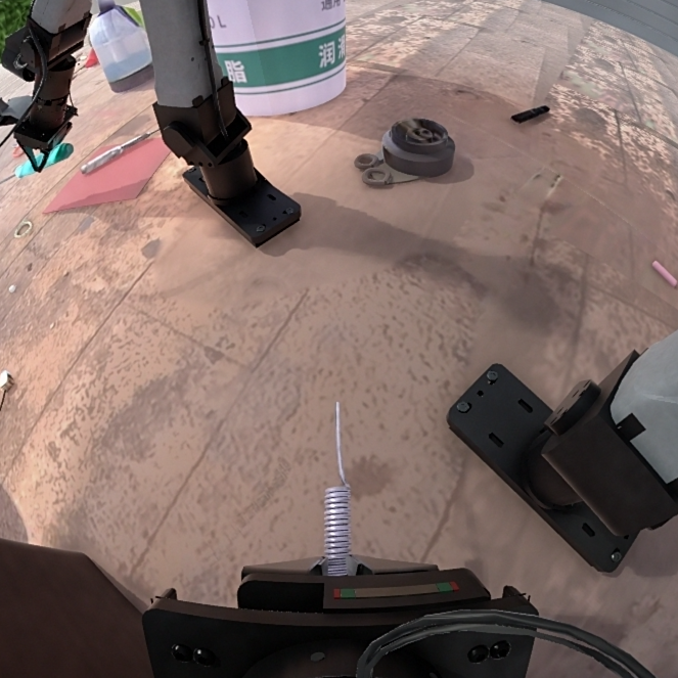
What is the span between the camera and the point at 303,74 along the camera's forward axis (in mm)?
527

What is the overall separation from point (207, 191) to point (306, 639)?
0.471 metres

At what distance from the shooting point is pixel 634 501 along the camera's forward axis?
133mm

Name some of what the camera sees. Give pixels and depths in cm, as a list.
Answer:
- red sheet [89, 189]: 53.5 cm
- black stepped cylinder [411, 155]: 44.8 cm
- plastic bottle [121, 58]: 69.8 cm

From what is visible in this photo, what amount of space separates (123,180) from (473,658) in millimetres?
692

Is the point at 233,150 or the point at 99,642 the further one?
the point at 233,150

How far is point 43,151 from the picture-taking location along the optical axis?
0.417 m

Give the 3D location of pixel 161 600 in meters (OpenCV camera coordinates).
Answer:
(-0.045, 0.067, 0.076)

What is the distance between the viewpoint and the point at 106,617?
19.5cm

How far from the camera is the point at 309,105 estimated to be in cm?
58.6

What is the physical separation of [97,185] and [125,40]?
0.520 meters

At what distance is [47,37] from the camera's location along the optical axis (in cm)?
25.4

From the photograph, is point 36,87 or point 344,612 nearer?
point 344,612

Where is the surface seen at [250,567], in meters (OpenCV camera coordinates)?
(-0.027, 0.070, 0.102)

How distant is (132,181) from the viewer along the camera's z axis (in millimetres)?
525

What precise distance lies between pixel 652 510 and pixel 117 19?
1.207m

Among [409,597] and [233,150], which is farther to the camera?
[233,150]

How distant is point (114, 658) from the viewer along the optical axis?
0.509 feet
